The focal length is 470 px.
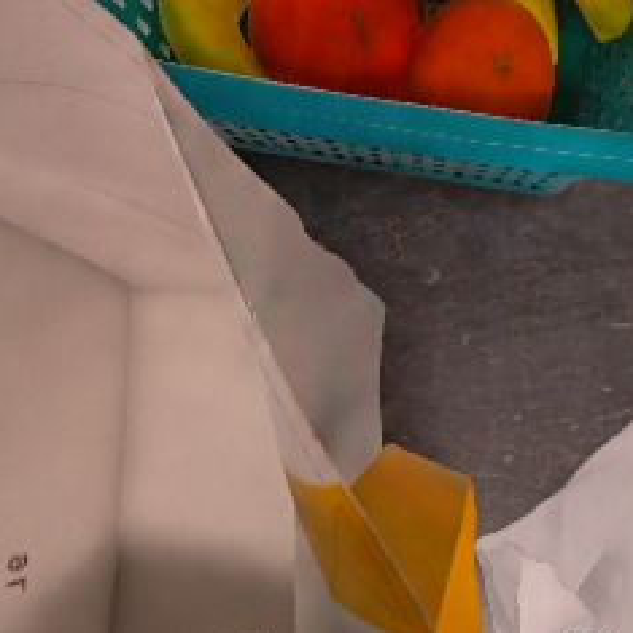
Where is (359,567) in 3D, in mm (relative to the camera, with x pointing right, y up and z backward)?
(7, -36, -60)

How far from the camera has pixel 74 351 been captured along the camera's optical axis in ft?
0.855

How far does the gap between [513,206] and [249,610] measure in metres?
0.276

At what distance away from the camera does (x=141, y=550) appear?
269mm

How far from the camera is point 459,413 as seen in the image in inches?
10.00

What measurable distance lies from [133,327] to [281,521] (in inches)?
5.41

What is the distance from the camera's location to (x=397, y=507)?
6.6 centimetres

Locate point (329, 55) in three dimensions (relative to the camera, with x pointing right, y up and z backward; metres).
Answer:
(0.013, 0.100, -0.233)

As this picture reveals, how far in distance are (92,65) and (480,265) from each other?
23.1cm

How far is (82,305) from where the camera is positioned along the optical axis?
26.8 centimetres

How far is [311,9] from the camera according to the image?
0.748ft

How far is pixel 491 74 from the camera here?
21.9 cm

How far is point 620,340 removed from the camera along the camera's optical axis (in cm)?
24.5

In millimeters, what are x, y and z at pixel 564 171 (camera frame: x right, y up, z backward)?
(92, 48, -172)

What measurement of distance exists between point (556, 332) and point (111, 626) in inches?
11.96

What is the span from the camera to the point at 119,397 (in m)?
0.284
